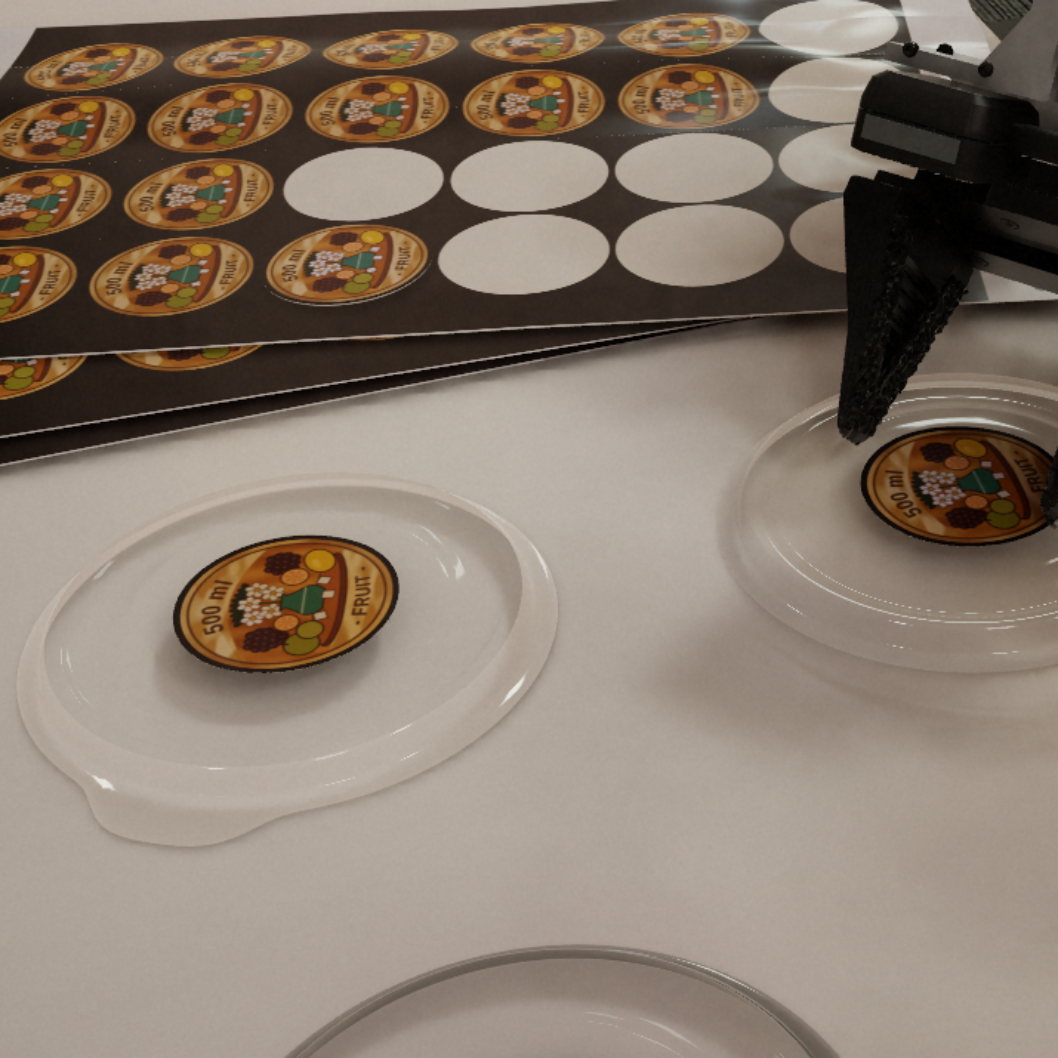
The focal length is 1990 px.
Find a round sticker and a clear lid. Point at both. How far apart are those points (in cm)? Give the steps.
Round sticker: pixel (308, 585), depth ~ 58.0 cm
Clear lid: pixel (86, 709), depth ~ 54.1 cm
Offset across the image ~ 6.0 cm
Depth offset = 58.0 - 54.1 = 3.9 cm
Total distance = sqrt(offset across the image**2 + depth offset**2) = sqrt(6.0**2 + 3.9**2) = 7.2 cm
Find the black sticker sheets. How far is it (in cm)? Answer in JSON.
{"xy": [147, 382], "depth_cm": 68.1}
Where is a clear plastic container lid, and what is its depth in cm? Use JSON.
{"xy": [981, 613], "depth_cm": 57.2}
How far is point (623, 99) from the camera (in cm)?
85.3
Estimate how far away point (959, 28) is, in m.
0.905
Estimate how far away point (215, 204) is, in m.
0.782
